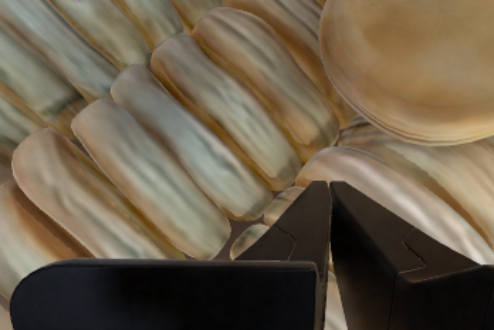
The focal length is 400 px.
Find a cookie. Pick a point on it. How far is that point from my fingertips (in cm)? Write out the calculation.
Where the fingertips would meet: at (327, 199), depth ≈ 11.1 cm
Cookie: at (199, 216), depth ≈ 17.2 cm
Ahead = object depth − fingertip depth = 17.2 − 11.1 = 6.1 cm
Right of the fingertips ≈ -4.7 cm
Down from the fingertips ≈ 1.5 cm
Total distance = √(ahead² + right² + down²) = √(6.1² + (-4.7)² + 1.5²) = 7.8 cm
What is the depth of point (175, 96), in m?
0.21
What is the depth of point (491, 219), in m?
0.15
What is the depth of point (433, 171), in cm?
16.1
